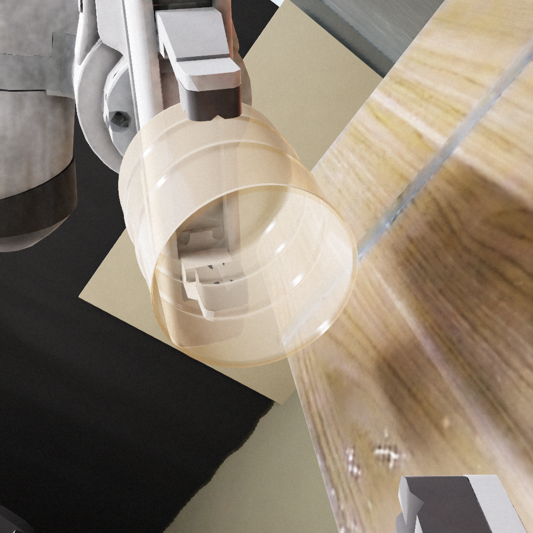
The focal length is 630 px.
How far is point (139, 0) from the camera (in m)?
0.216
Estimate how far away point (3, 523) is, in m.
1.779
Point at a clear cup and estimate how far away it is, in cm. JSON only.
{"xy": [287, 267], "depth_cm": 22.4}
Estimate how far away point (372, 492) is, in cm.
36.7
